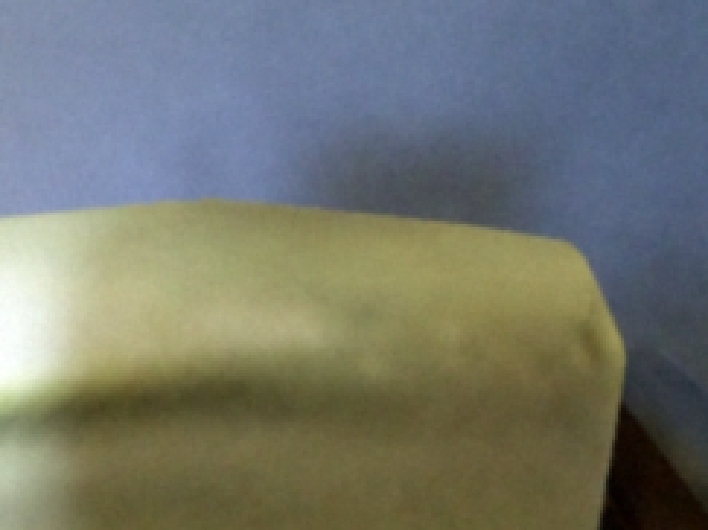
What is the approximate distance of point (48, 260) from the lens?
6.7 centimetres

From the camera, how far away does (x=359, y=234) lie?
0.072m

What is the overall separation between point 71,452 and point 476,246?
20 mm

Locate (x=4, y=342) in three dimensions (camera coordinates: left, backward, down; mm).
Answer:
(13, -63, 3)

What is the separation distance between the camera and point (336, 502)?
64mm

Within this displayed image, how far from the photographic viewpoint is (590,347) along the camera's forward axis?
68 mm

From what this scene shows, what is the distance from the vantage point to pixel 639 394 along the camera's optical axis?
3.10 inches

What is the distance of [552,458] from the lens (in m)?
0.067

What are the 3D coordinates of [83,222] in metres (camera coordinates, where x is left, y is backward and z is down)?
(0.011, -0.073, -0.002)

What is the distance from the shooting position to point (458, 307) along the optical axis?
6.7 centimetres

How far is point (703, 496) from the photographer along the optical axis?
6.7 centimetres

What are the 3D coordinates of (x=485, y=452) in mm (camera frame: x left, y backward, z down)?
(-5, -65, 7)

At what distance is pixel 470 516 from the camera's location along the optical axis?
0.214ft
